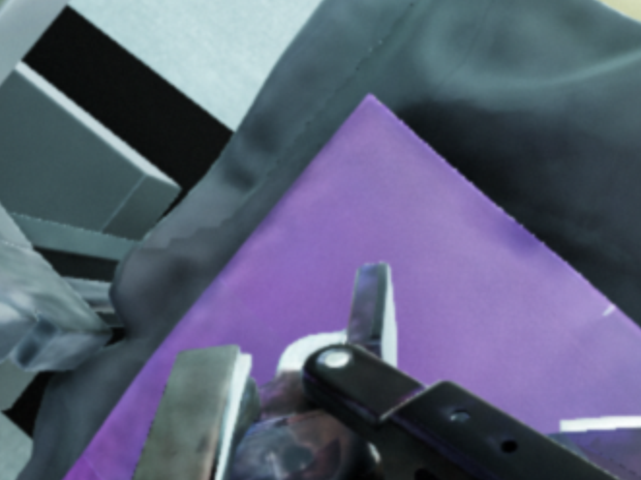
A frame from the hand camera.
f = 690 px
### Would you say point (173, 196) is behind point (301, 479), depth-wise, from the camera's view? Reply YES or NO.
YES

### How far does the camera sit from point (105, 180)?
89.4cm

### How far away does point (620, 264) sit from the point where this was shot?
22.3cm

